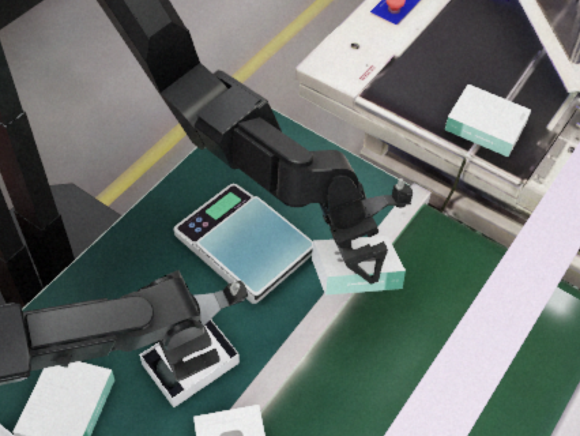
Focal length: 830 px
<question>From where this photo was taken, how far away is the digital scale seen at (x=253, y=256)?
(1) 140 centimeters
(2) 276 centimeters
(3) 544 centimeters
(4) 71 centimeters</question>
<answer>1</answer>
<question>Check whether the distance from the camera to the spot at pixel (x=91, y=162) is below 400 centimeters.
(1) No
(2) Yes</question>
<answer>2</answer>
<question>What's the additional depth of the spot at pixel (x=165, y=191) compared with the spot at pixel (x=7, y=410)?
(1) 25 centimeters
(2) 36 centimeters</question>
<answer>1</answer>
